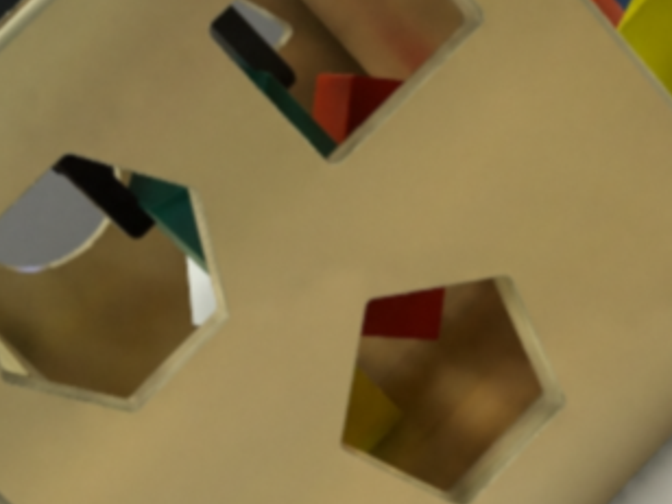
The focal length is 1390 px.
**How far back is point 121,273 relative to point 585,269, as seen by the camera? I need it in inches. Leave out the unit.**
4.2

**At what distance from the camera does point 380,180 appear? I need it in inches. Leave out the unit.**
9.8

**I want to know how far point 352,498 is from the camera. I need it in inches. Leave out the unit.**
10.0

